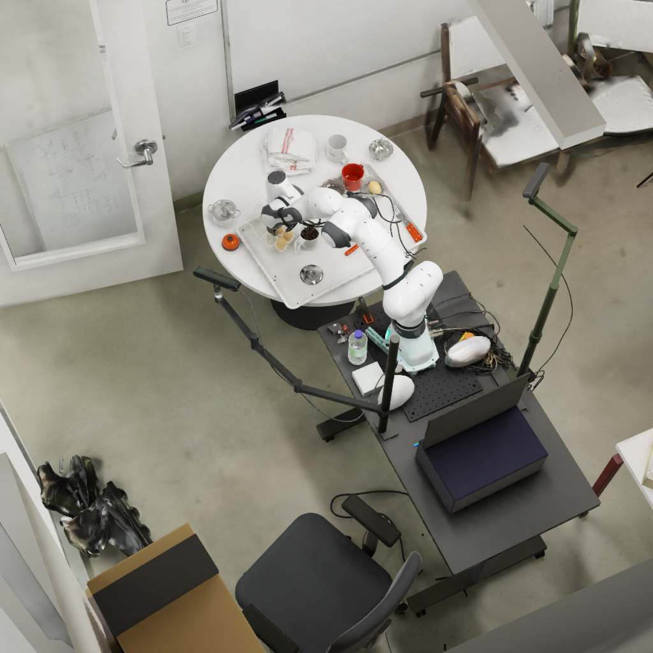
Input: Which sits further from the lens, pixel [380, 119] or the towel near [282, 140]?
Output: Pixel [380, 119].
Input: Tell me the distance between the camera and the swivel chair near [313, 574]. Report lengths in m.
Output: About 4.54 m.
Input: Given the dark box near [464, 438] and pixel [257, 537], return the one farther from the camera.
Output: Pixel [257, 537].
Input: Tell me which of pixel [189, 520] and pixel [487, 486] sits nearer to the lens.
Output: Pixel [487, 486].
